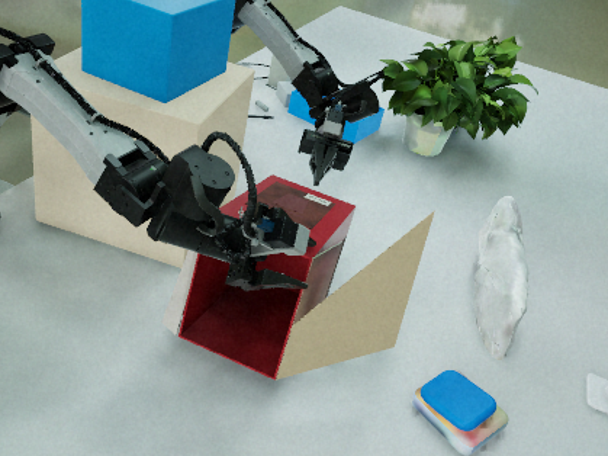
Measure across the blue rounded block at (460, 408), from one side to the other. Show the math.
Physical size ~ 9.3 cm
Edges: (438, 431), (480, 389)
Size in the image = sqrt((480 - 438)**2 + (431 - 389)**2) = 59 px
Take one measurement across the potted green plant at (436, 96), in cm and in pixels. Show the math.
Physical size ~ 36.8 cm
Edges: (389, 110), (520, 74)
Size in the image = sqrt((520 - 389)**2 + (110 - 74)**2) = 136 px
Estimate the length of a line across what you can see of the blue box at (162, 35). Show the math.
Physical size ~ 25.4 cm
Edges: (81, 25), (229, 44)
Size in the image = sqrt((229 - 81)**2 + (44 - 25)**2) = 149 px
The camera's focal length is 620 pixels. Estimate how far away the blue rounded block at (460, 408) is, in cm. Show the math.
Depth = focal length * physical size / size in the image = 620 * 9.3 / 59 = 97.7 cm
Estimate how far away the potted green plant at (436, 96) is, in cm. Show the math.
Depth = focal length * physical size / size in the image = 620 * 36.8 / 136 = 167.8 cm
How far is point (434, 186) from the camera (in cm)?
157.9
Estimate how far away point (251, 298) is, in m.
1.071
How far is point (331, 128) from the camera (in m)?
1.138
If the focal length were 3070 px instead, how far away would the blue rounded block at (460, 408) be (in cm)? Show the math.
Depth = focal length * physical size / size in the image = 3070 * 9.3 / 59 = 483.9 cm
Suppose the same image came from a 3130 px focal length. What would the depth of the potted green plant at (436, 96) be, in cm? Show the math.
Depth = focal length * physical size / size in the image = 3130 * 36.8 / 136 = 846.9 cm
